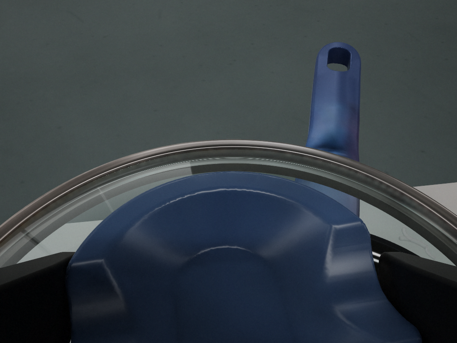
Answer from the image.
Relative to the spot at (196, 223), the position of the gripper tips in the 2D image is lower.
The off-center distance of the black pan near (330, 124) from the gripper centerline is 6.0 cm to the right.
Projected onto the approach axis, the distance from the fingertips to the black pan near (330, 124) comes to 17.1 cm.
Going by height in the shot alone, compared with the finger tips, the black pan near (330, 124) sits higher.
